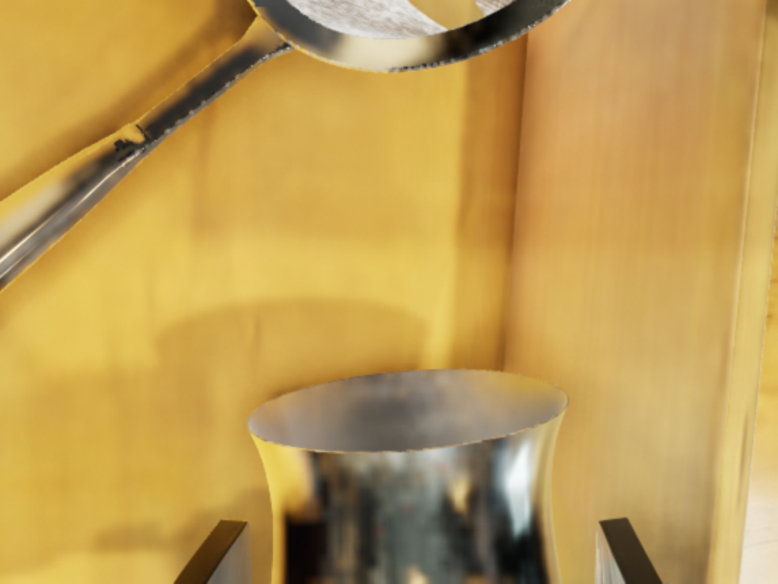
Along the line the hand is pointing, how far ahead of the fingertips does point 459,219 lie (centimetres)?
That'd be 5.0 cm.
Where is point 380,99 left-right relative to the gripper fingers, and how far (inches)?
Roughly 0.5 in to the left for point 380,99.
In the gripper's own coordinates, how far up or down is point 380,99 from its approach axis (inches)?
Move 4.4 in up.
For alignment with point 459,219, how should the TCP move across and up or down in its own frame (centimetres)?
Move the gripper 0.9 cm to the right and 7.8 cm up.
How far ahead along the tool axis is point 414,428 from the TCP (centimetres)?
About 2.5 cm.
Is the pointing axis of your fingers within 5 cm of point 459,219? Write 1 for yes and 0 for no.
0
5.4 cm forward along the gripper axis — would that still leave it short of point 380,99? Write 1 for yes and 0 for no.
0
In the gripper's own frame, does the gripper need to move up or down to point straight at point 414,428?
Shift up.
